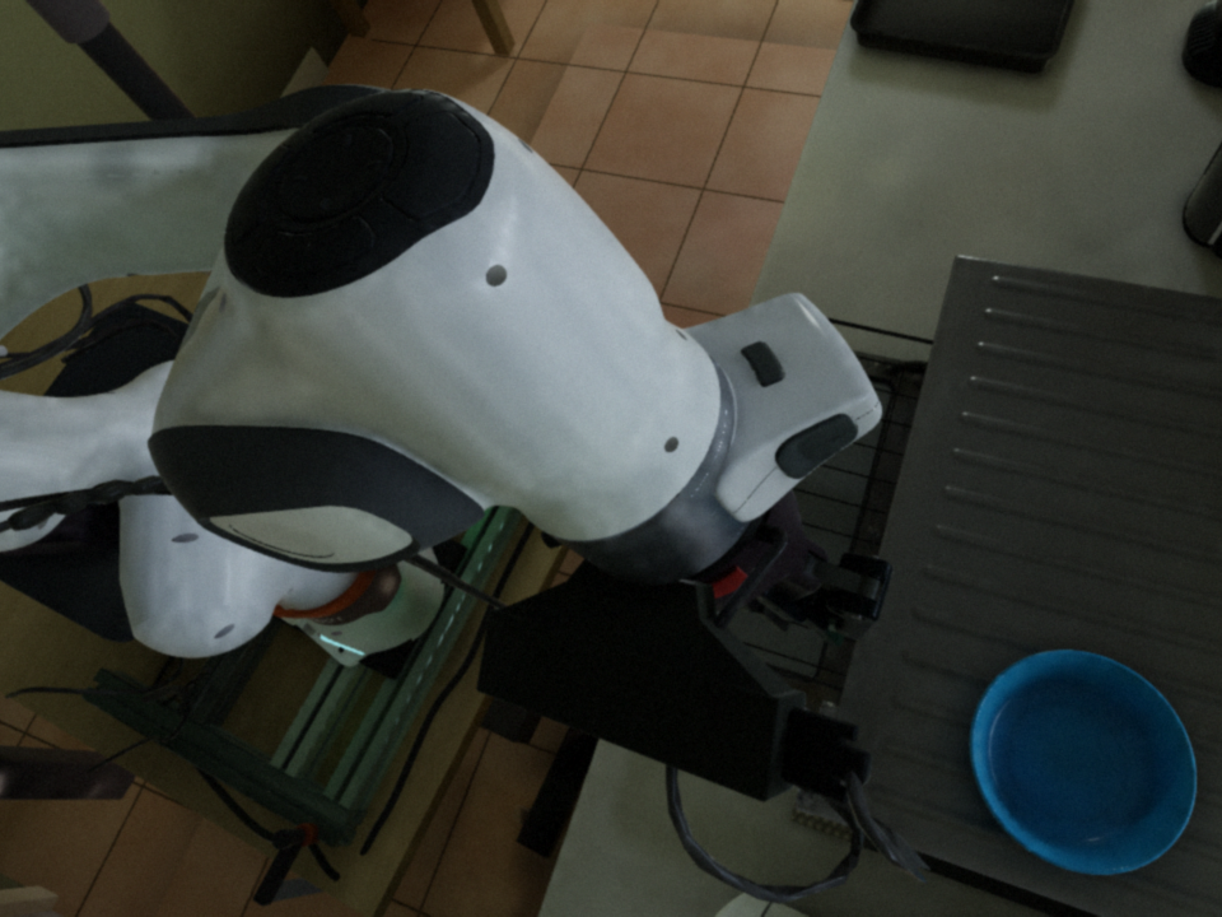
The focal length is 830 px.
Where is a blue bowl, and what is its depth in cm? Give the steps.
Pixel: (1088, 758)
Edges: (1010, 835), (1156, 689)
Size in pixels = √((1156 − 1010)² + (835 − 689)²) = 206 px
Actual size ≈ 11.6 cm
Distance from the camera = focal length × actual size ÷ size in pixels = 830 × 11.6 ÷ 206 = 46.7 cm
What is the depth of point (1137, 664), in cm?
50.7
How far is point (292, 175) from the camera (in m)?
0.205
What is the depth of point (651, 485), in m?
0.266
